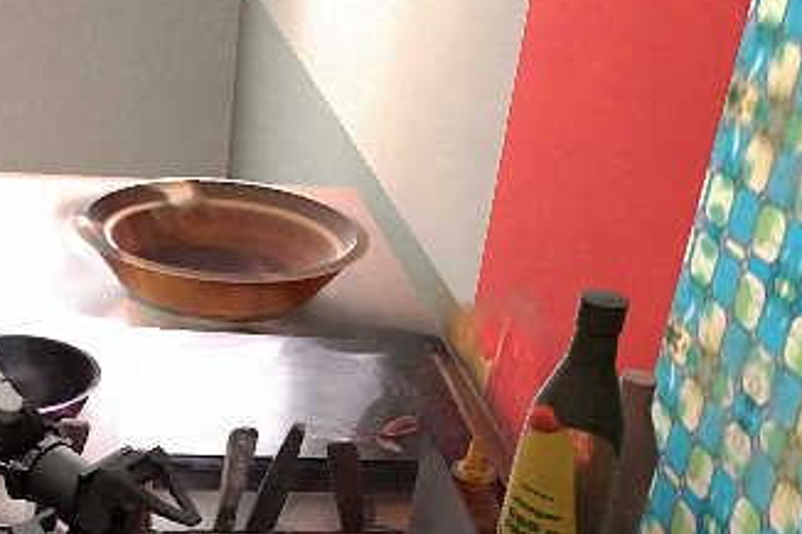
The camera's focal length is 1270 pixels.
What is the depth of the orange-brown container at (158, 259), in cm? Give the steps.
Real size: about 35.5 cm
Edge pixels: (95, 248), (369, 248)
Size in pixels = 369 - 95 = 274 px
Distance = focal length * real size / size in pixels = 1270 * 35.5 / 274 = 164.5 cm
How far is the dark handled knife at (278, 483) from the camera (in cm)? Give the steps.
Real size: about 10.7 cm
Edge pixels: (252, 533), (304, 437)
Size in pixels = sqrt((304 - 252)^2 + (533 - 437)^2) = 109 px
Distance = focal length * real size / size in pixels = 1270 * 10.7 / 109 = 124.7 cm
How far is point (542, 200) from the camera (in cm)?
135.9
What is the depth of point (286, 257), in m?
1.81
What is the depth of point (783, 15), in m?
0.91
